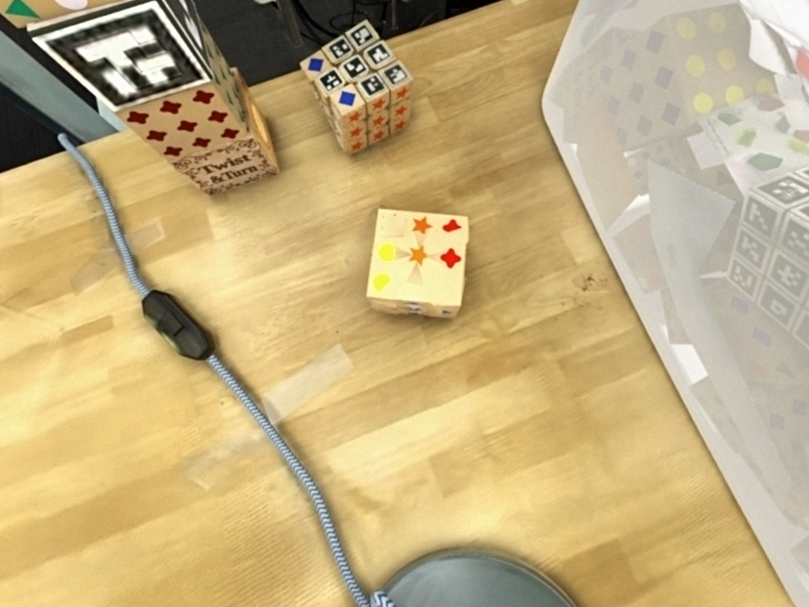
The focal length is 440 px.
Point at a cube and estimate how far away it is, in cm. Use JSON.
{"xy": [340, 78], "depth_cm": 29.4}
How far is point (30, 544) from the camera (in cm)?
27.8
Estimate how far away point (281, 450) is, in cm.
28.1
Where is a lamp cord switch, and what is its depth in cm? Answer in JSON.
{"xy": [164, 309], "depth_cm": 29.8}
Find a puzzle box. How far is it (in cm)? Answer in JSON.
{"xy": [226, 163], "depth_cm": 30.3}
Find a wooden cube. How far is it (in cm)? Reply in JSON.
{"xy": [411, 277], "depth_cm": 25.6}
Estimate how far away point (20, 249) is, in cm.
33.3
